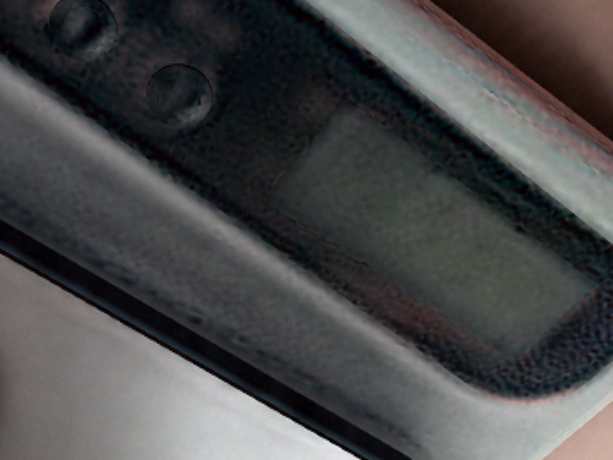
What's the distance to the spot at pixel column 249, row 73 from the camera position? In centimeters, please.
13.3 cm.
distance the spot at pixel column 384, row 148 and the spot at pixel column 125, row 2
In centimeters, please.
~4.0 cm
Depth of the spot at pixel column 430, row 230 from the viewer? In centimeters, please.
I'd say 14.4 cm.
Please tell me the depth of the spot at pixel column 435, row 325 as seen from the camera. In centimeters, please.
15.2 cm, roughly.
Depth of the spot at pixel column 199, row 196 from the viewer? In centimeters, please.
Roughly 14.1 cm.
